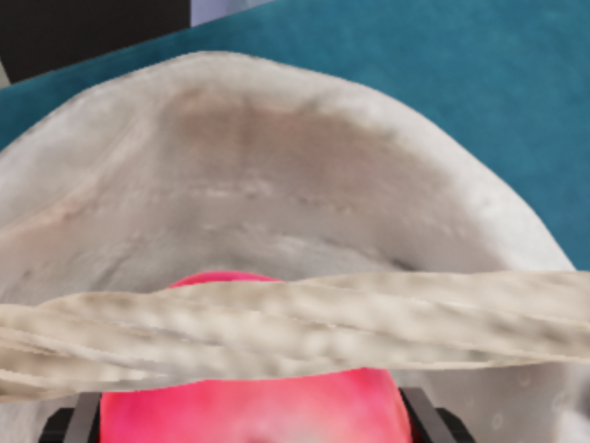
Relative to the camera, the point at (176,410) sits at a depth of 0.129 m.
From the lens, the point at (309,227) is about 0.279 m away.
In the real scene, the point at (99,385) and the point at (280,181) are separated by 0.184 m, point to point.
